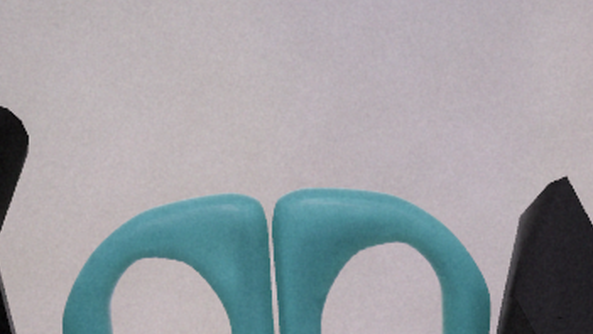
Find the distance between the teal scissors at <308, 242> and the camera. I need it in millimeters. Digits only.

129

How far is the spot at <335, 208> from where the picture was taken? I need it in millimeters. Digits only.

129

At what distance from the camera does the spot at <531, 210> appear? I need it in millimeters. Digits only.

125

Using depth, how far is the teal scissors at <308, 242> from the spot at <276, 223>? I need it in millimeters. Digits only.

5

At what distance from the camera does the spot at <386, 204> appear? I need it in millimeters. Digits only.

129

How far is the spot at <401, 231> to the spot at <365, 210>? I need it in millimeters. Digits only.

5

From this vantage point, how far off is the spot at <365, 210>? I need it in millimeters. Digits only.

129

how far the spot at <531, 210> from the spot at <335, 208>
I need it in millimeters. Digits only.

24

